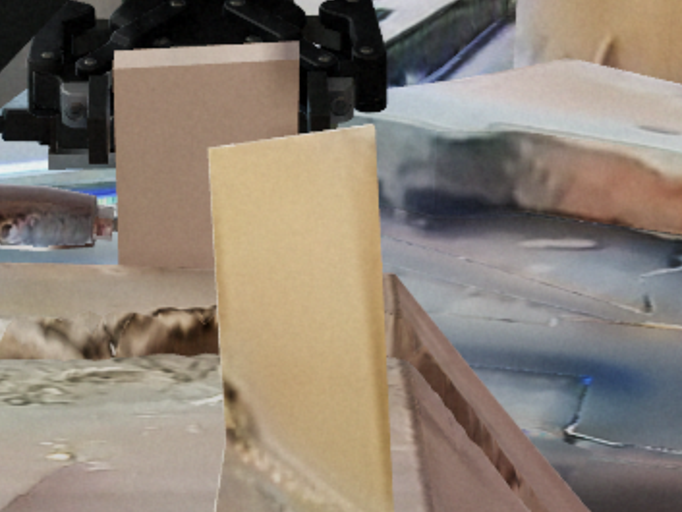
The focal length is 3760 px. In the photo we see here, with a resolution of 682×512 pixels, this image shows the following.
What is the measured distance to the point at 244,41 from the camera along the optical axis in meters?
1.566

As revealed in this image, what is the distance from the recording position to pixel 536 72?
2.250 meters

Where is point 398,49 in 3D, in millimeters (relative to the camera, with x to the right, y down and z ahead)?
(36, -127, 2301)

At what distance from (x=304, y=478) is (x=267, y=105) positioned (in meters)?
0.309

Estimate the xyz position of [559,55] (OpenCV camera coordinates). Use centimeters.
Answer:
(13.7, -12.6, 235.6)

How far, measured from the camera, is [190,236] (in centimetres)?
139.0

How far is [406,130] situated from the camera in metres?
2.062

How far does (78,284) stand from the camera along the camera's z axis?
1.371m

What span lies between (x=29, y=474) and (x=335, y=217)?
0.161 m

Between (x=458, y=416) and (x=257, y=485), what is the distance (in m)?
0.275

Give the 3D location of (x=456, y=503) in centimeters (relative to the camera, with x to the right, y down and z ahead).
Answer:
(3.7, 7.9, 119.7)

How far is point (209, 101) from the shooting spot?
136.1 cm

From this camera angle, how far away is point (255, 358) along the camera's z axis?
107.5 centimetres

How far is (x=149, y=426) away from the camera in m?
1.223

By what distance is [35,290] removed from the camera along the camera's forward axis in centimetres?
136.2

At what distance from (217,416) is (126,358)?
67 millimetres

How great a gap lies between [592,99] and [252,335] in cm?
112.0

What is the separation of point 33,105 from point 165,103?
205 mm
